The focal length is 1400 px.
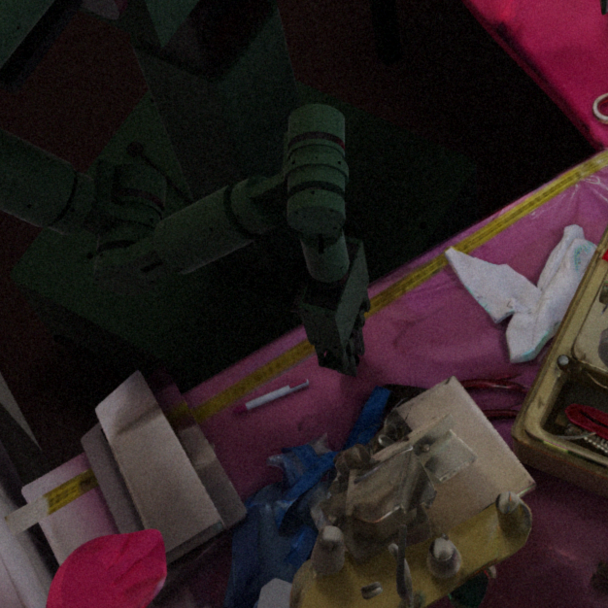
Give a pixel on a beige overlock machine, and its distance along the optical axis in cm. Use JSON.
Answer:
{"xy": [396, 484], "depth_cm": 138.9}

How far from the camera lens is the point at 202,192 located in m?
2.067

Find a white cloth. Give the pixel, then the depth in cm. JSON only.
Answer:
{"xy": [541, 320], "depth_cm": 163.1}

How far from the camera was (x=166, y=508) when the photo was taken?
1553 mm

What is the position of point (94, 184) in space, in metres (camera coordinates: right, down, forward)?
(-0.231, -0.132, 1.557)

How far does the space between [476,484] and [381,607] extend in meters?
0.181

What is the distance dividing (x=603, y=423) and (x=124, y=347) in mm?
936

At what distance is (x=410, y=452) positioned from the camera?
139.7cm

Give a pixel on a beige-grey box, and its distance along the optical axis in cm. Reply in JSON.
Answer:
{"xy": [148, 433], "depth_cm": 159.7}

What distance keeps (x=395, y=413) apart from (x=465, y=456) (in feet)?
0.514

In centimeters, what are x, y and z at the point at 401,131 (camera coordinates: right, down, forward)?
(16.1, -28.4, 231.3)

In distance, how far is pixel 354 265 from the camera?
146.1 cm

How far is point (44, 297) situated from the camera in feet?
7.456

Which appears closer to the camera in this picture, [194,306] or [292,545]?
[292,545]

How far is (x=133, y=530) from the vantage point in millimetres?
1585

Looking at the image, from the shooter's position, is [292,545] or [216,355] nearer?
[292,545]

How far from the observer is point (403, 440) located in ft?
4.733

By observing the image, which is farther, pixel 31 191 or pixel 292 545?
pixel 292 545

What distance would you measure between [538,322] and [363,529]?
0.374m

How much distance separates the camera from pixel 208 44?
168.6 cm
